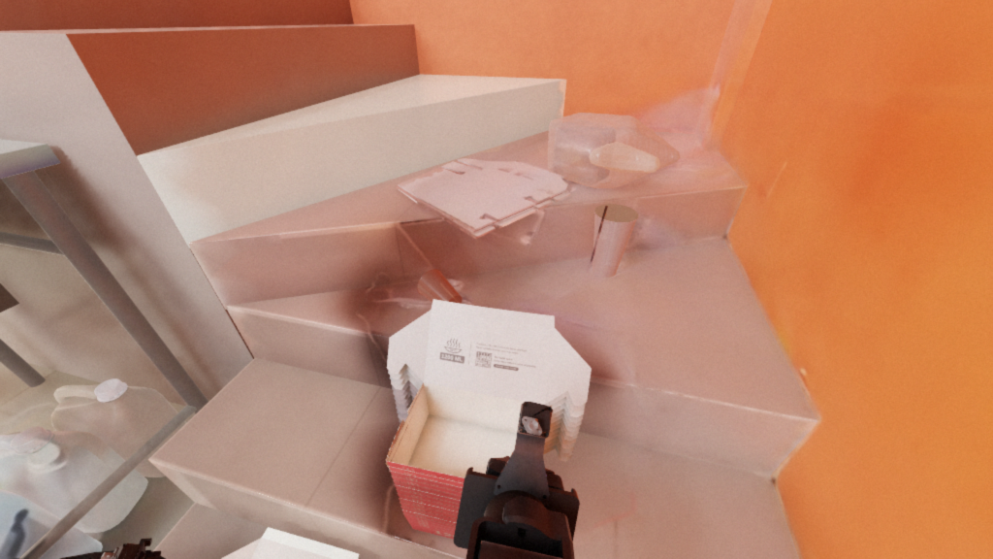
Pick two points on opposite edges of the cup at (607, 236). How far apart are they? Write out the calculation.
Actual span: about 16.2 cm
Opposite edges: (593, 271), (620, 204)
Span in the image = sqrt((620 - 593)^2 + (271 - 204)^2) = 72 px
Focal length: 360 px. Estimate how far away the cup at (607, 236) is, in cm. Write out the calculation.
Distance = focal length * actual span / span in the image = 360 * 16.2 / 72 = 81.0 cm
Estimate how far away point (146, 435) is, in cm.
87.4
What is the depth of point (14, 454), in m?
0.714
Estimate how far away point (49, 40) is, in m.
0.489
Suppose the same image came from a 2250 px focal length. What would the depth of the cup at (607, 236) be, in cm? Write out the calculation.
Distance = focal length * actual span / span in the image = 2250 * 16.2 / 72 = 506.2 cm
